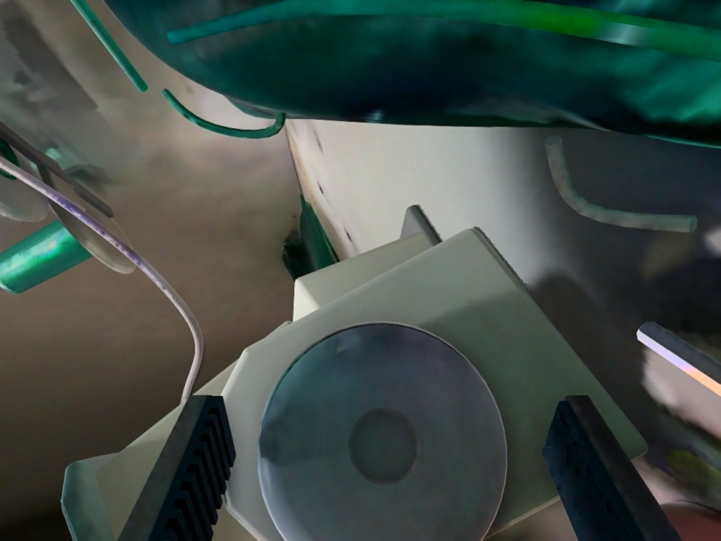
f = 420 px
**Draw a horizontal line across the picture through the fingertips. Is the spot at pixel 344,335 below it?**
Nope.

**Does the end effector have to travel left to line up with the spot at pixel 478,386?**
Nope.

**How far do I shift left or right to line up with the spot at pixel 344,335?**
The sideways correction needed to align the end effector with the spot at pixel 344,335 is 0.012 metres left.

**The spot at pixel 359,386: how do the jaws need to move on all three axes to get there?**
The fingertips will meet the spot at pixel 359,386 after a gripper-frame move of 0.008 metres left, 0.003 metres up and 0.012 metres forward.

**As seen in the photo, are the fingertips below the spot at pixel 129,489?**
Nope.

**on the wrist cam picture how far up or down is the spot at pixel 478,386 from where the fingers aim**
In the tool frame, the up-or-down offset from the tool line to the spot at pixel 478,386 is 0.002 metres up.

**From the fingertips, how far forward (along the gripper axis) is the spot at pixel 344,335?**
In the pointing direction, the distance still to close between the jaws and the spot at pixel 344,335 is 0.025 metres.

